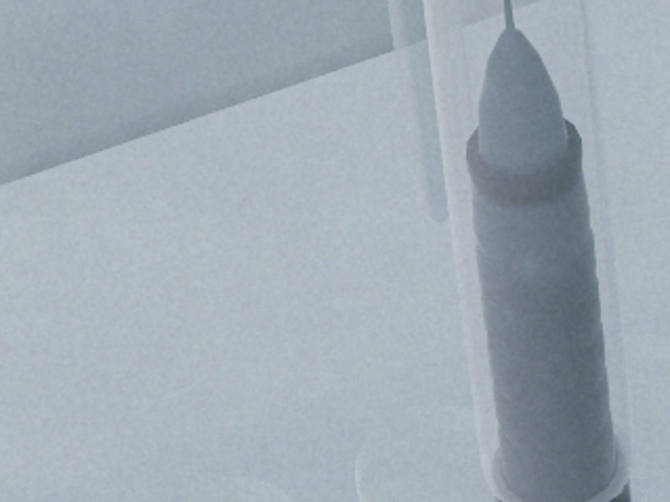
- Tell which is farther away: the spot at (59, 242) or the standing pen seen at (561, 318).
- the spot at (59, 242)
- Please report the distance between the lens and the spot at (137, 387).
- 459 mm
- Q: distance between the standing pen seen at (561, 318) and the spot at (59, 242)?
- 157 mm
